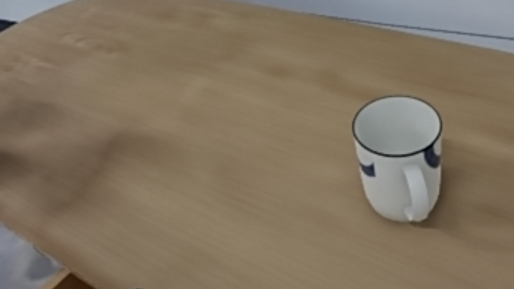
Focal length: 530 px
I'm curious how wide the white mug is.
2.8 in.
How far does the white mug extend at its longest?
4.6 in.
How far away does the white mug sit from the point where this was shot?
21.0 in.
